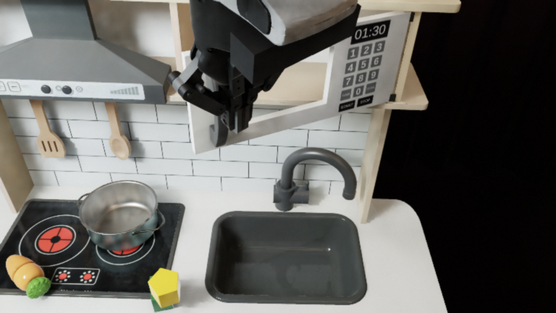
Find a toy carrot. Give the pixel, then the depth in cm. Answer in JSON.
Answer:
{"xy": [14, 263], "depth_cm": 67.5}

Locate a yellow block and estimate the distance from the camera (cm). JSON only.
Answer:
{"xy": [167, 292], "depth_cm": 60.5}

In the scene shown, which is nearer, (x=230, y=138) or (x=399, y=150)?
(x=230, y=138)

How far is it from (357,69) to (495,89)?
3.912ft

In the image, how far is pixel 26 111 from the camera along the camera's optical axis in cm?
75.6

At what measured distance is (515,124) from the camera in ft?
5.442

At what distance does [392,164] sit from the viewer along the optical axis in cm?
176.8

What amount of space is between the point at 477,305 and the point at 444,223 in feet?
1.013

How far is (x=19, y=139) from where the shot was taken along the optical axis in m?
0.790

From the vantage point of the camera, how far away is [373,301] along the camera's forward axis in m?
0.692

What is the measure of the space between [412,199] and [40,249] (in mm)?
1238

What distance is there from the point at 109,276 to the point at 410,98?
50.7 centimetres

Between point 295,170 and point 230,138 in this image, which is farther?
point 295,170

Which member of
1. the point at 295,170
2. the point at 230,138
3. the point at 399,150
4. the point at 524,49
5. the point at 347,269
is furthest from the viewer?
the point at 399,150

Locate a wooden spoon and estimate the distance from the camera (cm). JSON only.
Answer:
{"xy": [122, 144], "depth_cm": 76.5}

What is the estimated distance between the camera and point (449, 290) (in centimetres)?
136.2

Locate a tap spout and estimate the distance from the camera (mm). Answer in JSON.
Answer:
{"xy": [288, 178], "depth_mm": 785}

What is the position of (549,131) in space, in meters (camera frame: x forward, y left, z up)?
(1.599, -0.921, 0.085)

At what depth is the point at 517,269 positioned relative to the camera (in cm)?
142.9

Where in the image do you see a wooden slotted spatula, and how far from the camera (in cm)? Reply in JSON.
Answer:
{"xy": [48, 145], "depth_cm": 76.9}

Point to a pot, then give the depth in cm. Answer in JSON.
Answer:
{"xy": [124, 222], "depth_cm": 78.7}

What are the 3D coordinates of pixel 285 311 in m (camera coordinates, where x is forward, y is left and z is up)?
(0.674, -0.011, -0.221)

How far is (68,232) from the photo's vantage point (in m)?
0.768
